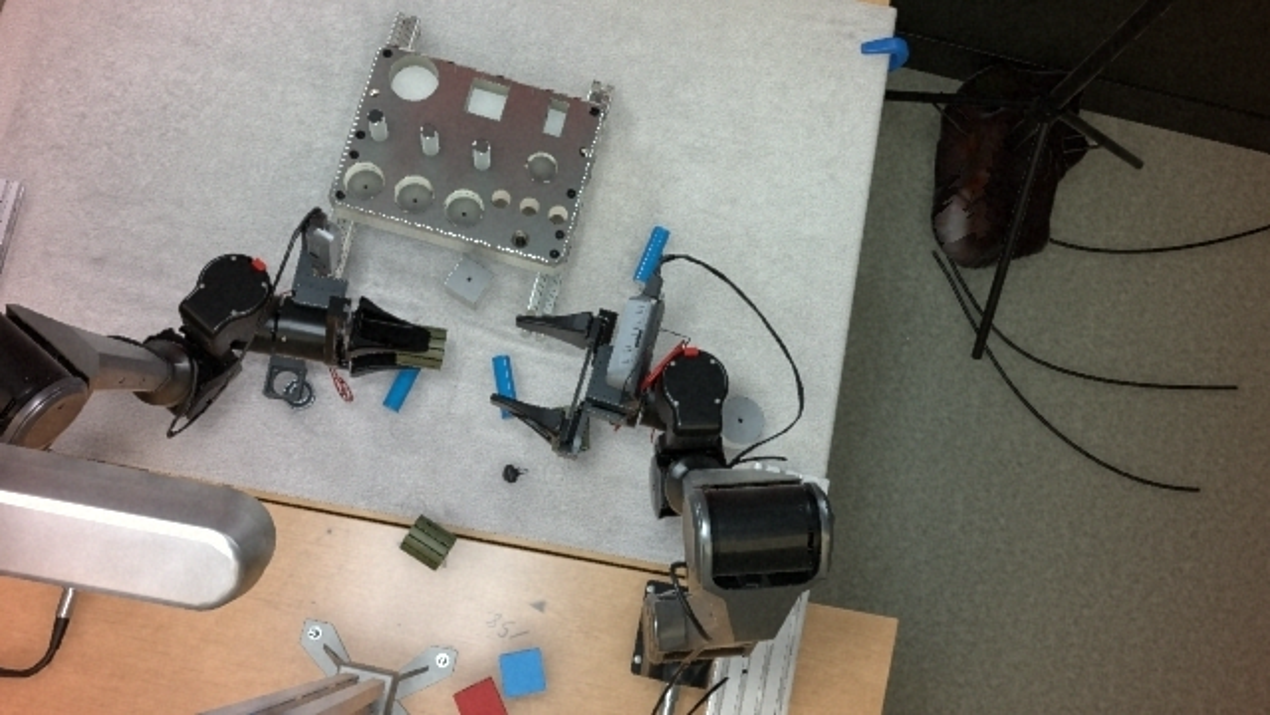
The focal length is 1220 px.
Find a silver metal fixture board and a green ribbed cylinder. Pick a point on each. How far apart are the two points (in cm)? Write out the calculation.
Silver metal fixture board: at (505, 161), depth ≈ 125.7 cm
Green ribbed cylinder: at (429, 362), depth ≈ 114.1 cm
Gap in the image plane ≈ 21.4 cm
Depth gap = 125.7 - 114.1 = 11.6 cm
Distance = sqrt(gap in the image plane^2 + depth gap^2) = sqrt(21.4^2 + 11.6^2) = 24.3 cm
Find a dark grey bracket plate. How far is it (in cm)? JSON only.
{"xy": [268, 388], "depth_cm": 123.1}
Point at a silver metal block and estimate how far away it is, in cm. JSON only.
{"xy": [475, 279], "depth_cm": 125.9}
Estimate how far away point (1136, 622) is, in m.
2.057
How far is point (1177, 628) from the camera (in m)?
2.063
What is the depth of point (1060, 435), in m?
2.107
